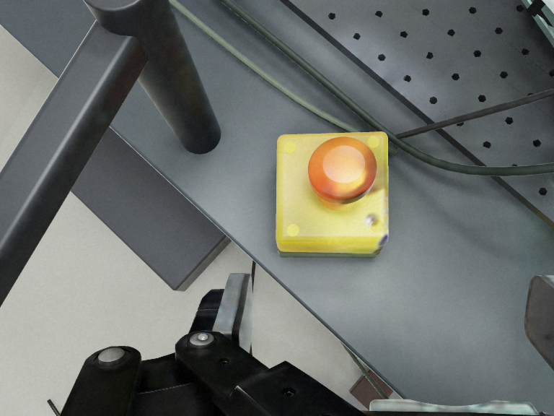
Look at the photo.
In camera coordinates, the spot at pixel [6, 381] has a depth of 107.7 cm.
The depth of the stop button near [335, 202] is 28.4 cm.
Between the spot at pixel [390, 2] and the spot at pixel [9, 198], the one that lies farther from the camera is the spot at pixel [390, 2].
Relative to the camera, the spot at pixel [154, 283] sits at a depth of 110.9 cm.
